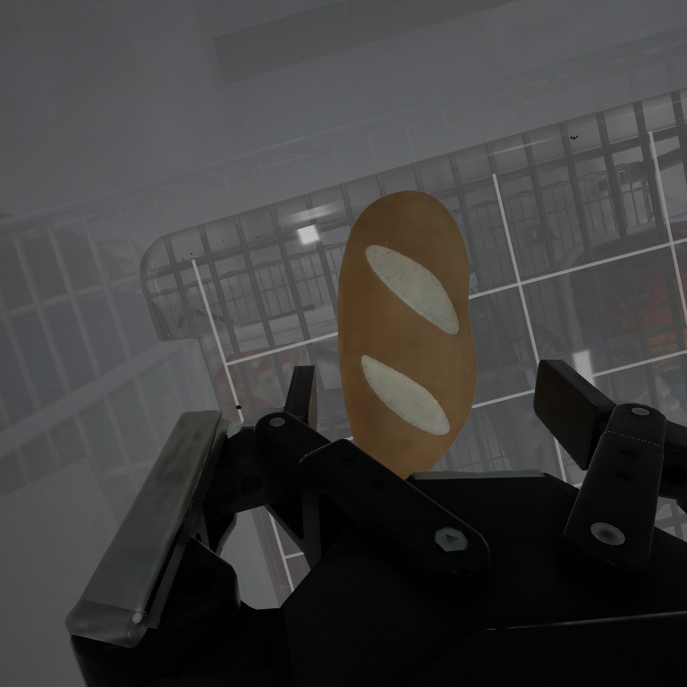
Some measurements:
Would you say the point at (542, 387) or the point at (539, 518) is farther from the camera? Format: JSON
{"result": "point at (542, 387)"}
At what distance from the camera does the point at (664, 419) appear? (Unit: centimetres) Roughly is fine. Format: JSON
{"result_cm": 11}
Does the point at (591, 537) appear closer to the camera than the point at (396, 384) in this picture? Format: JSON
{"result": true}
